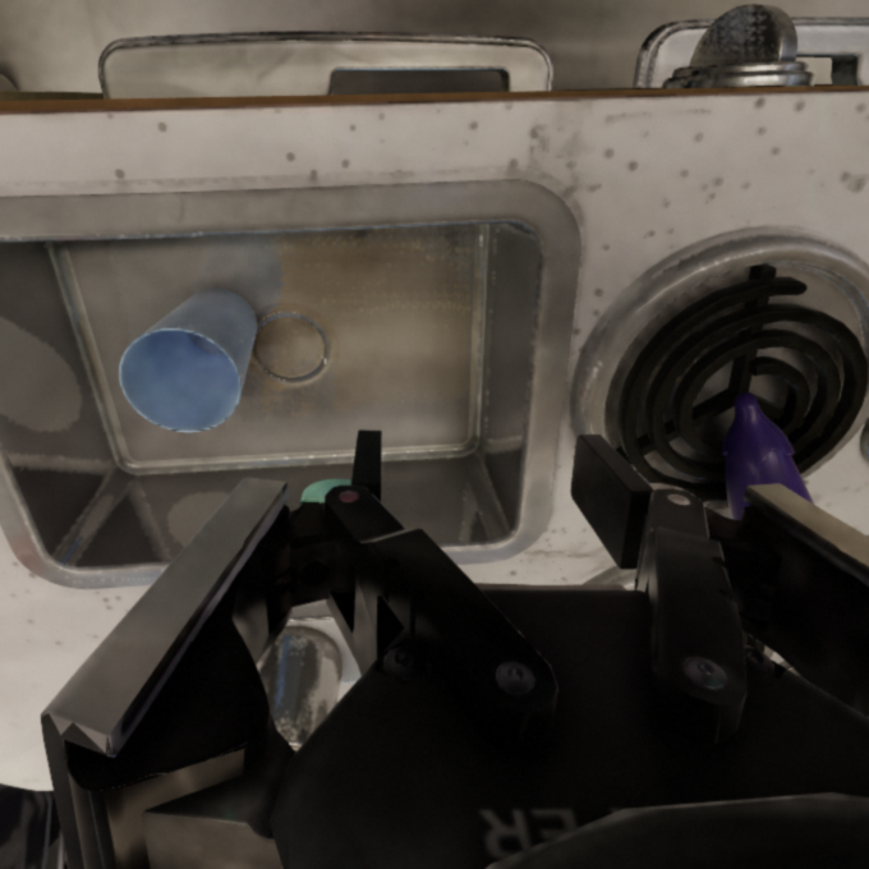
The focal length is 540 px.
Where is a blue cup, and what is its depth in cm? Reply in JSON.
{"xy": [199, 341], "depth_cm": 28.3}
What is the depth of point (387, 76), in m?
0.67
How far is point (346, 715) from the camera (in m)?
0.07
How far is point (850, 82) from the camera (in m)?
0.31
